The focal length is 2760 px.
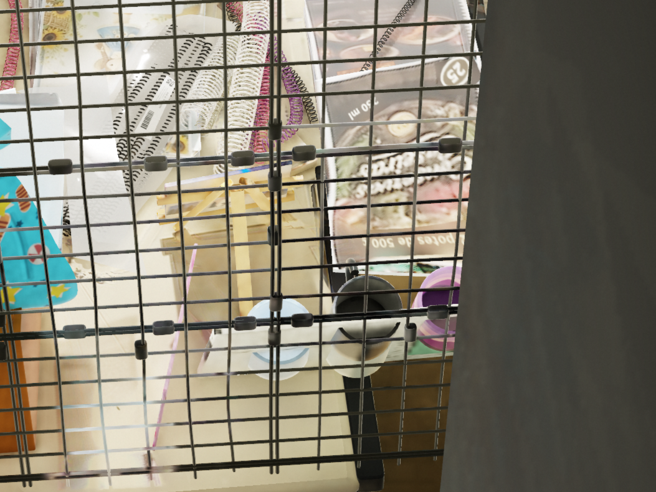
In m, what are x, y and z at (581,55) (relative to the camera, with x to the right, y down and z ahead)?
(0.180, -0.135, 1.959)

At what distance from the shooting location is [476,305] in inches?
106.32

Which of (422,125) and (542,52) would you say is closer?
(542,52)

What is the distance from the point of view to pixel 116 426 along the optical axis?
3.09 m

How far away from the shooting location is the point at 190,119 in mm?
3476

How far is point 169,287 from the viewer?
11.001 ft

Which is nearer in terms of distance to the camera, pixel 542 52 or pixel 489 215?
pixel 542 52

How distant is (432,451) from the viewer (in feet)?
10.44

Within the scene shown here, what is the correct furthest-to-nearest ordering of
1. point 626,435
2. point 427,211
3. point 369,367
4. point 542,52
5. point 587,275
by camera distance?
1. point 427,211
2. point 369,367
3. point 542,52
4. point 587,275
5. point 626,435

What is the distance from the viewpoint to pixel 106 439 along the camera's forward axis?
3.11m

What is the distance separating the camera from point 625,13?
1770mm

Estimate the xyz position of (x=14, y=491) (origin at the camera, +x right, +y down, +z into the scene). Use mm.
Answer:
(-360, 283, 3180)

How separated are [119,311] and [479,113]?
2.814 ft

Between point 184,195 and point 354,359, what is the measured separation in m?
0.31

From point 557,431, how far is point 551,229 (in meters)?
0.16

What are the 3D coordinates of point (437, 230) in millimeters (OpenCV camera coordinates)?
(112, -16, 2840)

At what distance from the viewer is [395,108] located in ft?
10.94

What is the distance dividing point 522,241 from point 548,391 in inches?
6.54

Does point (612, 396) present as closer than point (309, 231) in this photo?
Yes

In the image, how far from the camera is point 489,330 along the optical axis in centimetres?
260.7

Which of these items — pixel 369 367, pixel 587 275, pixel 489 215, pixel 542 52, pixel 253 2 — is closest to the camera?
pixel 587 275

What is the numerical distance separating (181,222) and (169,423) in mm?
379

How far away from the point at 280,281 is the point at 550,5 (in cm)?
84.6
